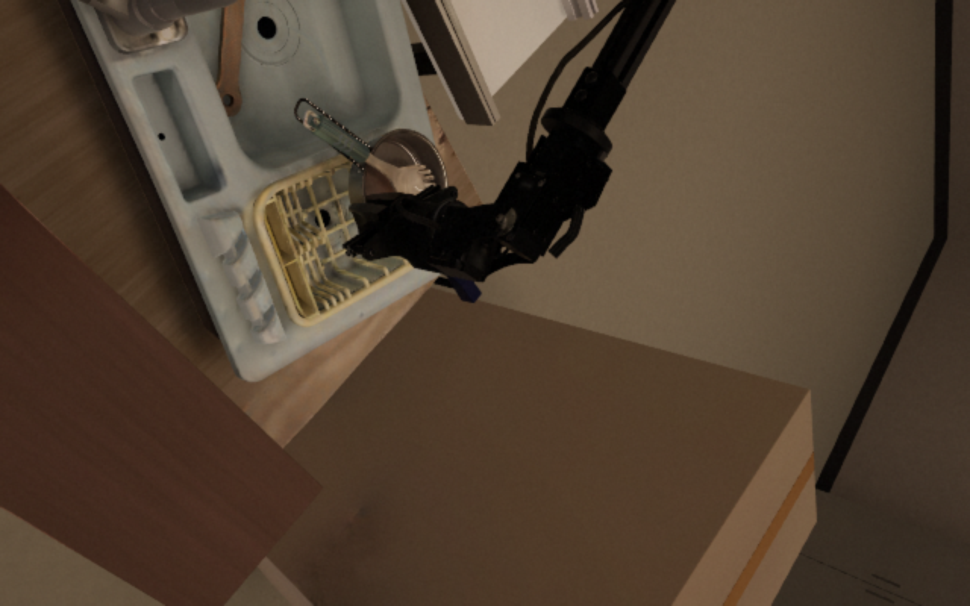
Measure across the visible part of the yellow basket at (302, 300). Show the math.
Real size ≈ 13.4 cm
Edge pixels: (286, 177), (356, 301)
Size in the image = √((356 - 286)² + (301 - 177)²) = 142 px
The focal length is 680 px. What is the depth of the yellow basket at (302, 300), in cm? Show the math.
Depth = focal length · real size / size in the image = 680 · 13.4 / 142 = 64.2 cm
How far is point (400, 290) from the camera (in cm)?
68.6
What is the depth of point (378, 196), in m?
0.550
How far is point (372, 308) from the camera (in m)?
0.665
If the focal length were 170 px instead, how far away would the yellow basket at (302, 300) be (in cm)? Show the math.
Depth = focal length · real size / size in the image = 170 · 13.4 / 142 = 16.0 cm
